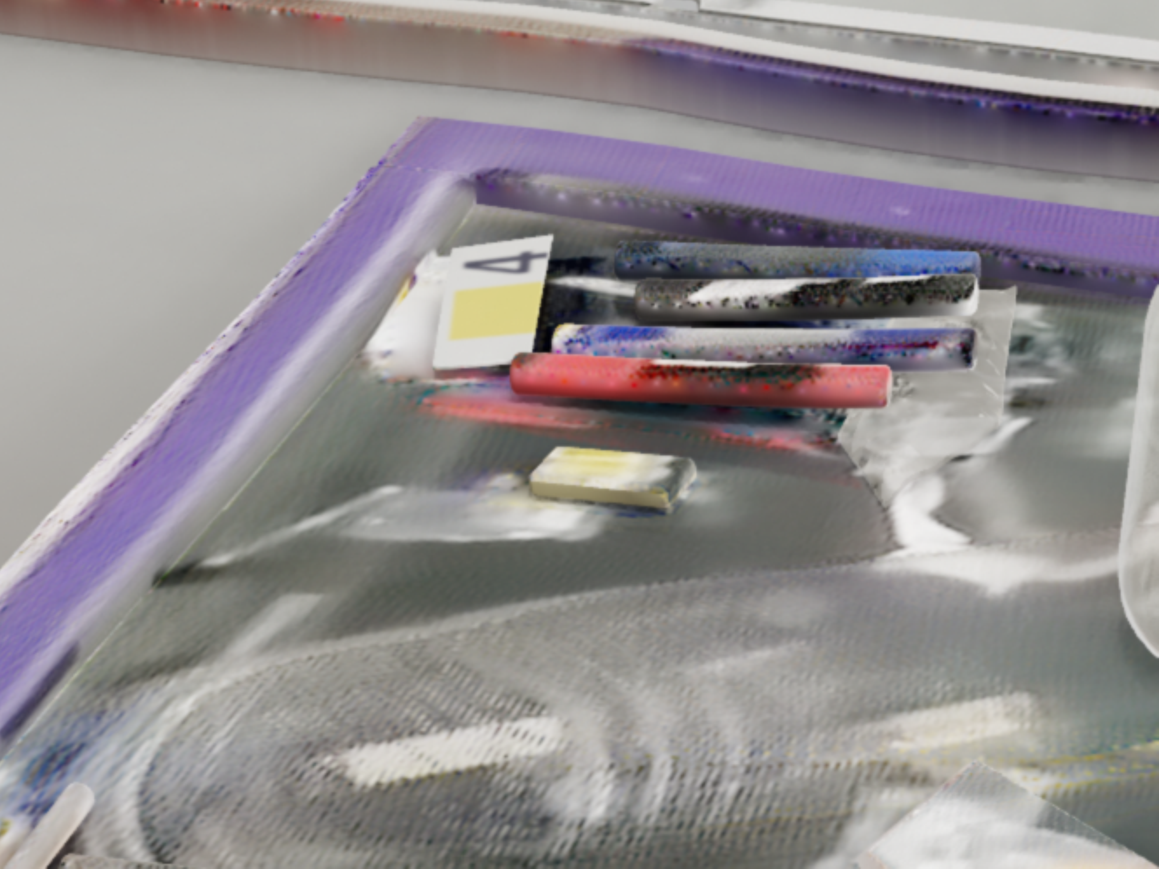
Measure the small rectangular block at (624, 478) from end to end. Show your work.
Real span ≈ 5.8 cm
Edge pixels: (534, 470), (689, 484)
Span in pixels = sqrt((689 - 534)^2 + (484 - 470)^2) = 156 px
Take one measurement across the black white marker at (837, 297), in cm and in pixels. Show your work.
Real span ≈ 13.8 cm
Edge pixels: (633, 301), (977, 295)
Span in pixels = sqrt((977 - 633)^2 + (301 - 295)^2) = 344 px
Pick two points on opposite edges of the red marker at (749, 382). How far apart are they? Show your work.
Real span ≈ 15.0 cm
Edge pixels: (509, 374), (891, 388)
Span in pixels = sqrt((891 - 509)^2 + (388 - 374)^2) = 382 px
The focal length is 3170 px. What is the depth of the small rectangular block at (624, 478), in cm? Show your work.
Distance = focal length * real span / span in pixels = 3170 * 5.8 / 156 = 117.9 cm
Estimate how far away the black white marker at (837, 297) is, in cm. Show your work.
Distance = focal length * real span / span in pixels = 3170 * 13.8 / 344 = 127.2 cm
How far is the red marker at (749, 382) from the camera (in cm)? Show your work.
Distance = focal length * real span / span in pixels = 3170 * 15.0 / 382 = 124.5 cm
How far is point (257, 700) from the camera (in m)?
1.09
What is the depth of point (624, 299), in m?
1.30
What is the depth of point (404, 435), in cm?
122.8
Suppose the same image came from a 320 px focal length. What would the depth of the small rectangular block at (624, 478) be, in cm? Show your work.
Distance = focal length * real span / span in pixels = 320 * 5.8 / 156 = 11.9 cm
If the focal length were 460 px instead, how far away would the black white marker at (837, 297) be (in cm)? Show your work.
Distance = focal length * real span / span in pixels = 460 * 13.8 / 344 = 18.5 cm
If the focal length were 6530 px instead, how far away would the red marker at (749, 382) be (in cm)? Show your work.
Distance = focal length * real span / span in pixels = 6530 * 15.0 / 382 = 256.4 cm
